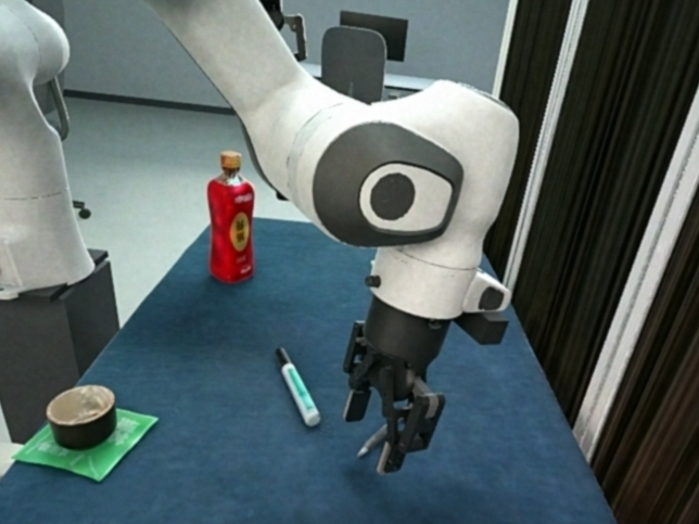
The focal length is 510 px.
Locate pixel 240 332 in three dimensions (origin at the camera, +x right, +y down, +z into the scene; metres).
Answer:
(-0.156, 0.104, 0.763)

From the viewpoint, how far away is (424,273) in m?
0.396

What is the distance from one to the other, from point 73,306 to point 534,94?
1.129 metres

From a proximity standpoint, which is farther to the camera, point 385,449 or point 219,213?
point 219,213

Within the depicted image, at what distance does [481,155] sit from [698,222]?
487 millimetres

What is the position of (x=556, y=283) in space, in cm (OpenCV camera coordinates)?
(46.1, 4.8, 108.1)

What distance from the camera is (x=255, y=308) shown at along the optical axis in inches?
32.56

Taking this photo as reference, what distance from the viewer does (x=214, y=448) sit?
0.559 metres

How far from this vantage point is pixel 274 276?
93.3cm

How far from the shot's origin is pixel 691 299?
66.5 centimetres

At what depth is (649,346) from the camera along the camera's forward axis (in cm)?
74.3

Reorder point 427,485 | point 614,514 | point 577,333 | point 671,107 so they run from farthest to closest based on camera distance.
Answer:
point 577,333 > point 614,514 > point 671,107 > point 427,485

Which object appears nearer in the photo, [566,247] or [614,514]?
[614,514]

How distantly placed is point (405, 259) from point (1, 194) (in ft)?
2.129

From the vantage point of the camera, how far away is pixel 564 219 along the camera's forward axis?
1064 millimetres

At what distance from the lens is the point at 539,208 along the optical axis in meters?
1.218

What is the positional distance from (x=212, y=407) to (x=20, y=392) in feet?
1.577
